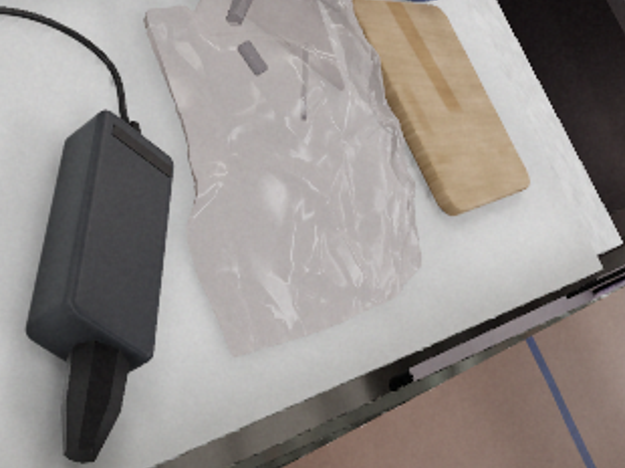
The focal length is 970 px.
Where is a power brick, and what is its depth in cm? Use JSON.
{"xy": [85, 251], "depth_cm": 37.0}
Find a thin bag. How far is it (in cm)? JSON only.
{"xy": [279, 79], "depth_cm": 50.2}
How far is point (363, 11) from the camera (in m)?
0.721
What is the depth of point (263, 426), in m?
1.535
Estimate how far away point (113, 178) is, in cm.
40.1
